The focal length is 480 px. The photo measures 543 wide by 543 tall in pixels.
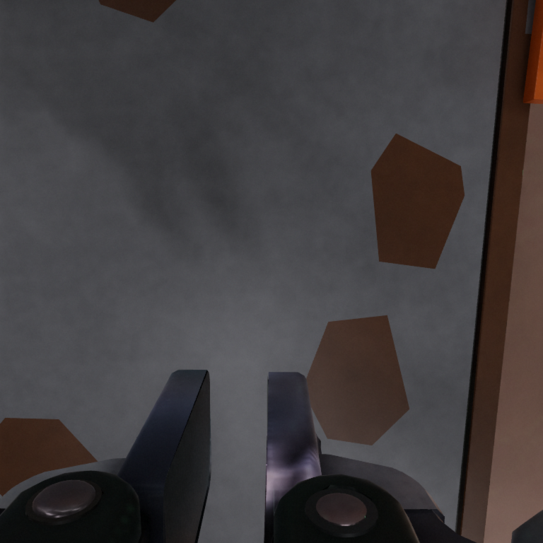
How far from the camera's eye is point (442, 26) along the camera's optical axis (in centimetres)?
13.0

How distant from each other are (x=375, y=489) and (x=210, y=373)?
4.08 inches

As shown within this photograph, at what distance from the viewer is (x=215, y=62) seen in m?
0.130

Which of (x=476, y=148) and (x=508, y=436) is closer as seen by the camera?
(x=476, y=148)

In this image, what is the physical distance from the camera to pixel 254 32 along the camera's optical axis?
0.424 feet

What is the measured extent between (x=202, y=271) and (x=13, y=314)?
0.184 ft

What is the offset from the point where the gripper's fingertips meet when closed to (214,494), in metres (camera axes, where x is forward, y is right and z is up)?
(0.063, -0.010, -0.043)

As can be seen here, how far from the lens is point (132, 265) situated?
0.138m

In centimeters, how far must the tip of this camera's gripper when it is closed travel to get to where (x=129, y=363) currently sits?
6.5

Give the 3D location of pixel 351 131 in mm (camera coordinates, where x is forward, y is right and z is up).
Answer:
(134, 22, 39)

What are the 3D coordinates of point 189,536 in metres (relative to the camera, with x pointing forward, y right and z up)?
(0.068, -0.011, -0.037)

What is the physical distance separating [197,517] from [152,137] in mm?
97

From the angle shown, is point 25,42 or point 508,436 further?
point 508,436

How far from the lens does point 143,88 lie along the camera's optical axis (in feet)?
0.428

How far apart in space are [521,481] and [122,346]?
26.4 cm

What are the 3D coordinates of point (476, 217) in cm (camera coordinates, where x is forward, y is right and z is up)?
(13.9, 5.9, 1.6)

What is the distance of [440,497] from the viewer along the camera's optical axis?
0.153 metres

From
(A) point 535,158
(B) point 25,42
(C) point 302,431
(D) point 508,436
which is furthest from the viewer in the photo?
(D) point 508,436

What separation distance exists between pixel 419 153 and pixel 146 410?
0.110 metres

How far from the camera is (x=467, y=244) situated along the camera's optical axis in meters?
0.140

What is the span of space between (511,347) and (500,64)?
0.621ft

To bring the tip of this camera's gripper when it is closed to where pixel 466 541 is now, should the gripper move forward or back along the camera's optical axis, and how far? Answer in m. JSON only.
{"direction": "back", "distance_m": 0.042}

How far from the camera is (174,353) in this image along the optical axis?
0.143 metres

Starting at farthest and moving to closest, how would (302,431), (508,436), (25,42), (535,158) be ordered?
(508,436) → (535,158) → (25,42) → (302,431)

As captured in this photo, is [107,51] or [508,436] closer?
[107,51]

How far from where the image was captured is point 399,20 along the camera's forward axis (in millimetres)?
130

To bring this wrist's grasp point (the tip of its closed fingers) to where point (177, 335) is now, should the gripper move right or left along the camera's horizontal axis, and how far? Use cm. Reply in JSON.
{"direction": "left", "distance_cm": 2.0}
